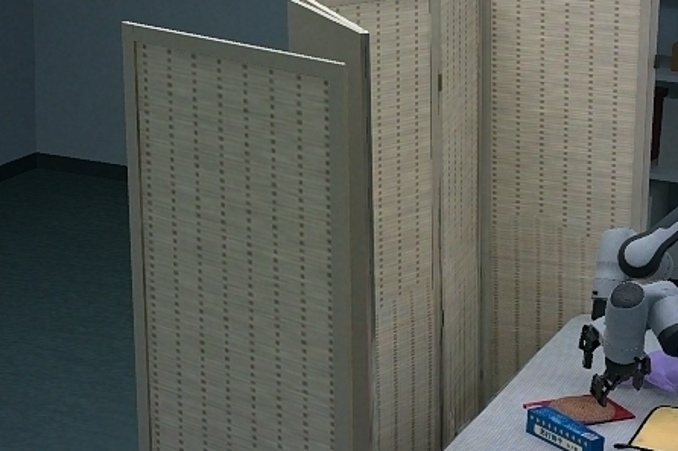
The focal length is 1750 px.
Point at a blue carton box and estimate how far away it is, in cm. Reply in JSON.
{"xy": [560, 432], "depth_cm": 396.1}
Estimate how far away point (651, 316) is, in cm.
369.0
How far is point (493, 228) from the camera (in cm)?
494.9
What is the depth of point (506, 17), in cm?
480.1
